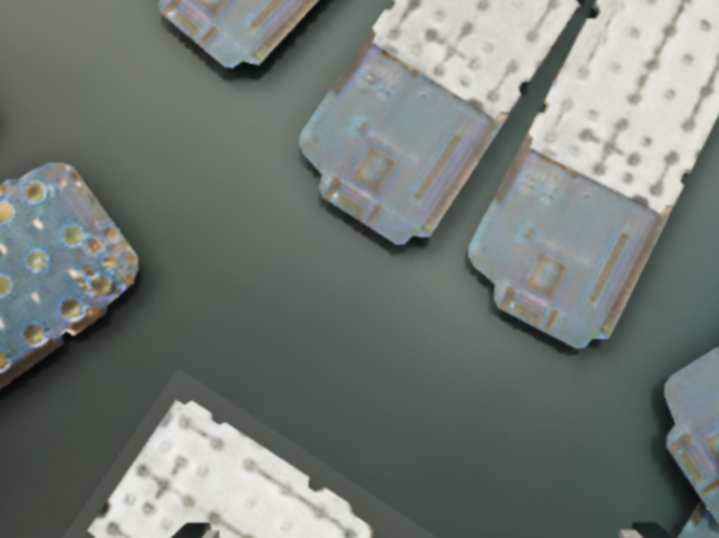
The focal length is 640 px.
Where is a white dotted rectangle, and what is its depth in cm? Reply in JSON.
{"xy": [646, 37], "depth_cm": 19.6}
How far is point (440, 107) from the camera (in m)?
0.192
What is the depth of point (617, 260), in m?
0.191
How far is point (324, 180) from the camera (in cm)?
19.0
